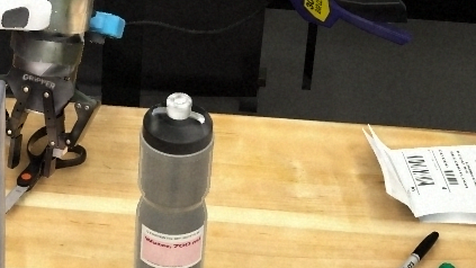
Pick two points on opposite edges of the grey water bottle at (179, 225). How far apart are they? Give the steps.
Actual span ≈ 7.2 cm
Edge pixels: (135, 222), (206, 228)
Span in the image = √((206 − 135)² + (228 − 222)²) = 71 px
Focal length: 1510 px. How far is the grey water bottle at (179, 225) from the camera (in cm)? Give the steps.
Depth = focal length × actual span / span in the image = 1510 × 7.2 / 71 = 153.1 cm
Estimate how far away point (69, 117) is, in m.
1.86
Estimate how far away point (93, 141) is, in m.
1.82
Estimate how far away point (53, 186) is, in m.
1.75
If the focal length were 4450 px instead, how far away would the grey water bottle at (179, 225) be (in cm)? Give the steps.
Depth = focal length × actual span / span in the image = 4450 × 7.2 / 71 = 451.3 cm
